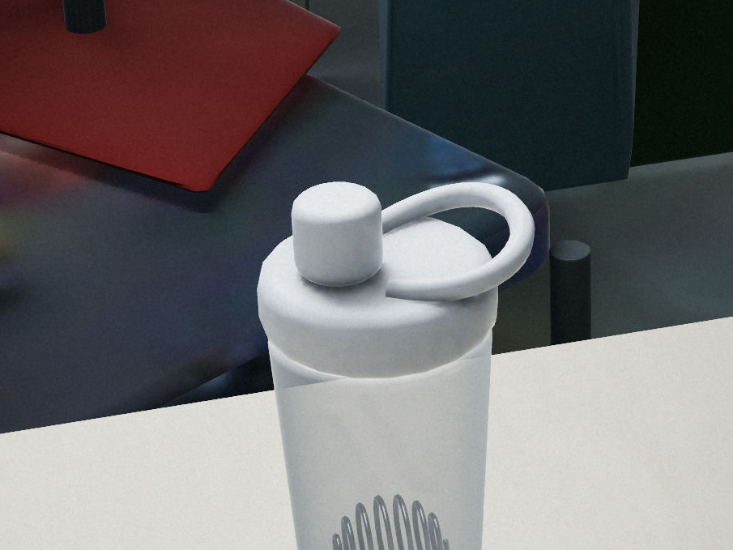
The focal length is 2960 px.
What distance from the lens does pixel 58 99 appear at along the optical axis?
1760mm

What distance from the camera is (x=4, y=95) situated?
176.8 centimetres

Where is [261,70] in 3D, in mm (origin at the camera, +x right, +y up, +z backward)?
(-64, 124, -1785)

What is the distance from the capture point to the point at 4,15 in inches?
73.49

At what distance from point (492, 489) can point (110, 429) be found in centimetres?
14.8

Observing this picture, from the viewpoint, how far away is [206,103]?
174.7 centimetres

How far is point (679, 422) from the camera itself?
1.087 metres

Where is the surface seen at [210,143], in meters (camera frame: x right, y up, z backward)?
(-0.090, 0.076, -1.704)

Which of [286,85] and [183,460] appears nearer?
[183,460]

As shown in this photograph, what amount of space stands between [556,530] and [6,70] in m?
0.846

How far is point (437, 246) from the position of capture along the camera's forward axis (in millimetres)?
936

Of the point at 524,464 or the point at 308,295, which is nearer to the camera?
the point at 308,295

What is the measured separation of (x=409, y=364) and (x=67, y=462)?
0.218m

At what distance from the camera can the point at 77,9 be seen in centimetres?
183.0

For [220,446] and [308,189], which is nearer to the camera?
[308,189]

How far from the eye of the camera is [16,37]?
183.7 centimetres

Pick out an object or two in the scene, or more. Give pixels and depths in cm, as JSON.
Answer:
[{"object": "clear shaker bottle", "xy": [372, 450], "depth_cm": 92.2}]

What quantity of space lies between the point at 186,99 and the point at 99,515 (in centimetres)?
72.7
